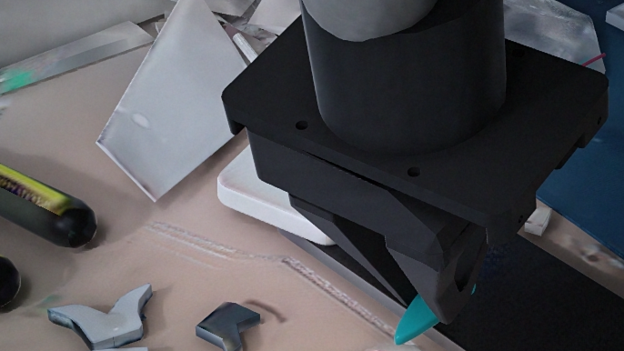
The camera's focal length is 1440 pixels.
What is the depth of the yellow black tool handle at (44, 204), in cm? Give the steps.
Real size ≈ 2.1 cm
Edge pixels: (31, 233), (52, 187)
Size in the image = √((52 - 31)² + (233 - 187)²) = 51 px
Distance from the camera = focal length · real size / size in the image = 1440 · 2.1 / 51 = 59.3 cm
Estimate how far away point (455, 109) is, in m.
0.402
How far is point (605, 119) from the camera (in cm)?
42.8
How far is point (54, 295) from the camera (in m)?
0.586
